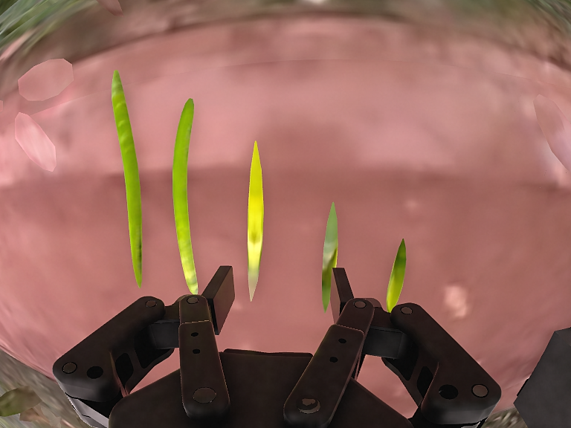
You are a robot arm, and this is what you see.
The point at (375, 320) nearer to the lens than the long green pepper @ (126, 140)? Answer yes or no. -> Yes
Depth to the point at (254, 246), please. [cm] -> 21.8 cm
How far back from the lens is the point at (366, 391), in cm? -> 6.8 cm
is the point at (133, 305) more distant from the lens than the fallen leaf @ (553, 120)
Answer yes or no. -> No
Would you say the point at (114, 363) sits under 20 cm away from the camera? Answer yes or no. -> Yes
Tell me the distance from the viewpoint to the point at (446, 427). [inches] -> 2.2 in
